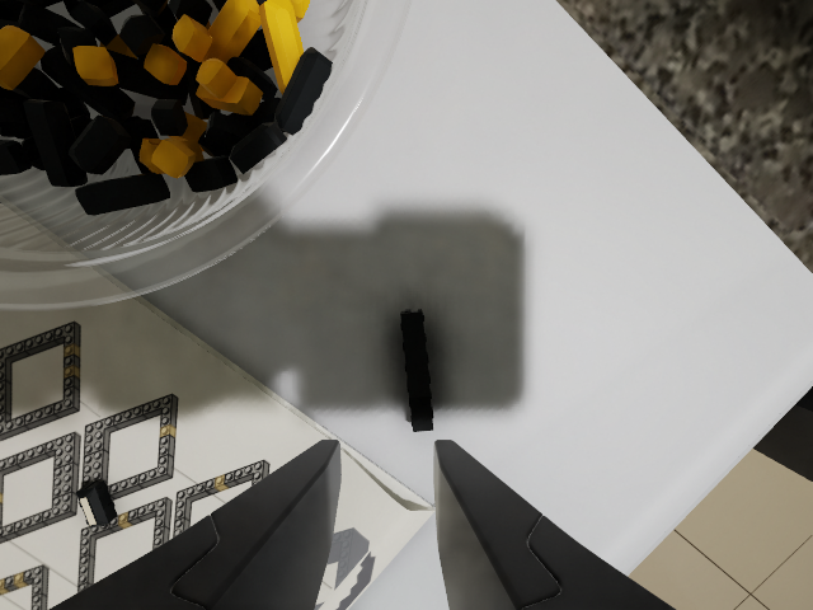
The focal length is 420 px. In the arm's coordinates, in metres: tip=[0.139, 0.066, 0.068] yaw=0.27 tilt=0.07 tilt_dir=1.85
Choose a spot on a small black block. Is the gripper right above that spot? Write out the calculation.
Small black block: pixel (93, 511)
Spot straight below the gripper: (394, 385)
Offset right in the image ≈ -0.104 m
Offset up in the image ≈ -0.042 m
Image right, in the arm's axes = (cos(yaw), sin(yaw)) = (cos(0.27), sin(0.27)) = (0.964, 0.267)
Image up, in the arm's axes = (-sin(yaw), cos(yaw)) = (-0.267, 0.964)
Move = offset right × image right + offset up × image up = -0.104 × (0.964, 0.267) + (-0.042) × (-0.267, 0.964) = (-0.089, -0.068) m
New position = tip + move = (0.139, 0.066) + (-0.089, -0.068) = (0.050, -0.002) m
Distance to move = √((-0.089)² + (-0.068)²) = 0.112 m
Lined up (within 0.02 m)? 0.112 ≥ 0.02, so no
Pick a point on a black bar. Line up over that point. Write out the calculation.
Black bar: pixel (417, 353)
Spot straight below the gripper: (394, 385)
Offset right in the image ≈ 0.007 m
Offset up in the image ≈ 0.015 m
Image right, in the arm's axes = (cos(yaw), sin(yaw)) = (cos(0.27), sin(0.27)) = (0.964, 0.267)
Image up, in the arm's axes = (-sin(yaw), cos(yaw)) = (-0.267, 0.964)
Move = offset right × image right + offset up × image up = 0.007 × (0.964, 0.267) + 0.015 × (-0.267, 0.964) = (0.003, 0.016) m
New position = tip + move = (0.139, 0.066) + (0.003, 0.016) = (0.142, 0.082) m
Distance to move = √(0.003² + 0.016²) = 0.016 m
Already lined up (within 0.02 m)? 0.016 < 0.02, so yes
